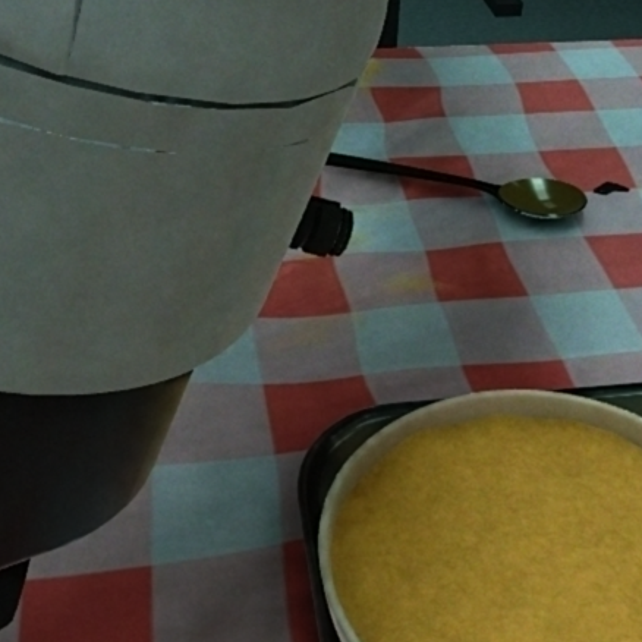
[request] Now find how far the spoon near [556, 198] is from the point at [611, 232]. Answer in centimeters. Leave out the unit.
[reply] 3.2
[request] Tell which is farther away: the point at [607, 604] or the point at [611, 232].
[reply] point at [611, 232]
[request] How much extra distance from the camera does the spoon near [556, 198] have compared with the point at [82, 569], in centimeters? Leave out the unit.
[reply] 16.9
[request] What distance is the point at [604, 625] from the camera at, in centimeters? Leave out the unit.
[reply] 25.1
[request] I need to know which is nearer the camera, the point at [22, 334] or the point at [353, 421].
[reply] point at [22, 334]
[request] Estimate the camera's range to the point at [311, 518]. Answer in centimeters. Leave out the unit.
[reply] 31.3
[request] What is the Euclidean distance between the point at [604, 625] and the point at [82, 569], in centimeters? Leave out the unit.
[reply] 16.2
